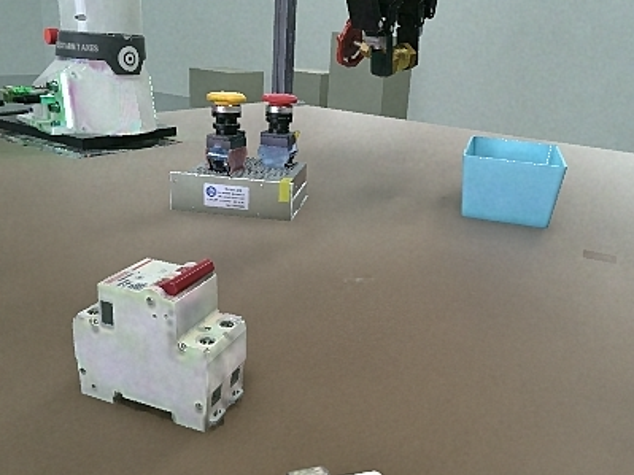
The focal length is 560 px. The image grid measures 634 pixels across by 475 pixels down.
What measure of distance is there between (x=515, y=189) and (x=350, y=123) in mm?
684

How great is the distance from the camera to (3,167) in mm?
710

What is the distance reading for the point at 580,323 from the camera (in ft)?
1.29

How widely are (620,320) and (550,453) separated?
17.8 centimetres

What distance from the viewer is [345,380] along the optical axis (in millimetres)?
319

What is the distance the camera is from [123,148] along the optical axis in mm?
848

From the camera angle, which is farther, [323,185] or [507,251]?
[323,185]

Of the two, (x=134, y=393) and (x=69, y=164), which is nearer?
(x=134, y=393)

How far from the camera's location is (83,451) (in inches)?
10.25

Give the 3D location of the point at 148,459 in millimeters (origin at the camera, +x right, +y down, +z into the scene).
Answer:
(-74, 98, 257)

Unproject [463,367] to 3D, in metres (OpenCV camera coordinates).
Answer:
(0.088, 0.078, 0.335)

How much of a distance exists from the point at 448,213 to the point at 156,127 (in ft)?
1.66

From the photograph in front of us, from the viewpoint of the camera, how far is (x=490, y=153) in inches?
28.10

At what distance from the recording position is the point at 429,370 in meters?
0.33

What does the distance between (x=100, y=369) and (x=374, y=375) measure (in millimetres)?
145

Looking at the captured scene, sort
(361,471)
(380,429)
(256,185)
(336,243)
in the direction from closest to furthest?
(361,471) → (380,429) → (336,243) → (256,185)

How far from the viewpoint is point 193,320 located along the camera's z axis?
27.4 cm
